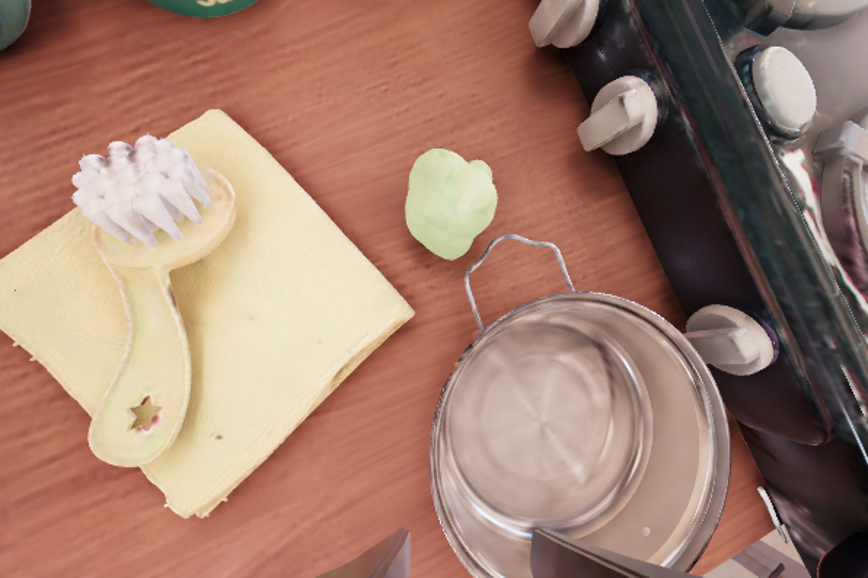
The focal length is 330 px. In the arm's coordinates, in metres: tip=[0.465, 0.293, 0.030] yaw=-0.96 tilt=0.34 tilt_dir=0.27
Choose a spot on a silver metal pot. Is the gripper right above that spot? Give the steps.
Silver metal pot: pixel (532, 441)
Going straight down, the gripper lands at: (448, 480)
Error right in the image ≈ 0.035 m
Error up in the image ≈ 0.008 m
Image right, in the arm's axes = (cos(yaw), sin(yaw)) = (cos(-0.96), sin(-0.96)) = (0.574, -0.819)
Image up, in the arm's axes = (-sin(yaw), cos(yaw)) = (0.819, 0.574)
Move = error right × image right + error up × image up = 0.035 × (0.574, -0.819) + 0.008 × (0.819, 0.574) = (0.027, -0.024) m
Goal = tip + move = (0.465, 0.293) + (0.027, -0.024) = (0.492, 0.269) m
Distance to move = √(0.027² + (-0.024)²) = 0.036 m
Lined up (within 0.02 m)? 0.036 ≥ 0.02, so no
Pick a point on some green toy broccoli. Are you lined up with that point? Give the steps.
Green toy broccoli: pixel (444, 226)
Going straight down, the gripper lands at: (448, 480)
Error right in the image ≈ -0.003 m
Error up in the image ≈ 0.088 m
Image right, in the arm's axes = (cos(yaw), sin(yaw)) = (cos(-0.96), sin(-0.96)) = (0.574, -0.819)
Image up, in the arm's axes = (-sin(yaw), cos(yaw)) = (0.819, 0.574)
Move = error right × image right + error up × image up = -0.003 × (0.574, -0.819) + 0.088 × (0.819, 0.574) = (0.070, 0.053) m
Goal = tip + move = (0.465, 0.293) + (0.070, 0.053) = (0.535, 0.346) m
Distance to move = √(0.070² + 0.053²) = 0.088 m
Lined up (within 0.02 m)? 0.088 ≥ 0.02, so no
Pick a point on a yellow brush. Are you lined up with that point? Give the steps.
Yellow brush: pixel (176, 204)
Going straight down, the gripper lands at: (448, 480)
Error right in the image ≈ -0.080 m
Error up in the image ≈ 0.089 m
Image right, in the arm's axes = (cos(yaw), sin(yaw)) = (cos(-0.96), sin(-0.96)) = (0.574, -0.819)
Image up, in the arm's axes = (-sin(yaw), cos(yaw)) = (0.819, 0.574)
Move = error right × image right + error up × image up = -0.080 × (0.574, -0.819) + 0.089 × (0.819, 0.574) = (0.027, 0.117) m
Goal = tip + move = (0.465, 0.293) + (0.027, 0.117) = (0.492, 0.410) m
Distance to move = √(0.027² + 0.117²) = 0.120 m
Lined up (within 0.02 m)? 0.120 ≥ 0.02, so no
